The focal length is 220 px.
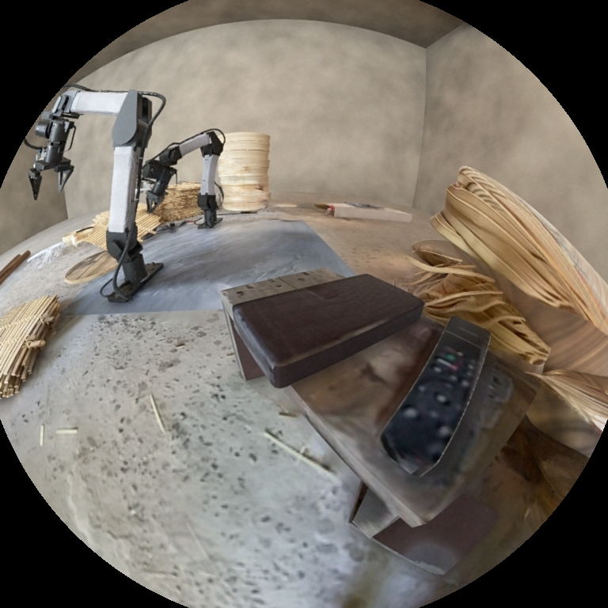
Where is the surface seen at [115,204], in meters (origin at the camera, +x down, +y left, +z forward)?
(-0.221, 0.420, 0.338)

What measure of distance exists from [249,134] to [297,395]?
1414mm

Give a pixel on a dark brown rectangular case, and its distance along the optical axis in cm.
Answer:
(294, 332), 15.1 cm

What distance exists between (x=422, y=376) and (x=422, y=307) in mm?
100

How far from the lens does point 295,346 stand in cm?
13.9

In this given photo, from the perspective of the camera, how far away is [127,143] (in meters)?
0.271

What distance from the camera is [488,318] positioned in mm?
247

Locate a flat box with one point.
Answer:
(347, 210)

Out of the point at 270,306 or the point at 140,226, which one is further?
the point at 140,226

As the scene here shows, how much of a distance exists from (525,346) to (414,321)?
0.209m

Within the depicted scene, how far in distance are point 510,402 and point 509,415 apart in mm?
14

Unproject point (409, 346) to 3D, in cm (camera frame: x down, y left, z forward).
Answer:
(3.5, -8.8, 17.0)

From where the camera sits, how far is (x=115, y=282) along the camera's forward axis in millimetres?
356

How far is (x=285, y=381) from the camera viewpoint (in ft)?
0.428

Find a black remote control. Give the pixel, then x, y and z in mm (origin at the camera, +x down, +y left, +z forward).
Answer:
(416, 438), at (63, -52, 82)

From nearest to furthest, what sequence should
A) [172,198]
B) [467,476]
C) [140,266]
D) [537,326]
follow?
1. [467,476]
2. [537,326]
3. [140,266]
4. [172,198]

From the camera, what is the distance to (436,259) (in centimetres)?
59.5

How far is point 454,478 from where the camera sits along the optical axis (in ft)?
0.235

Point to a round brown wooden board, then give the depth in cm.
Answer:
(94, 267), 52.8 cm

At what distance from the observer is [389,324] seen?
17.1cm

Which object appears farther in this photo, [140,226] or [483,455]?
[140,226]
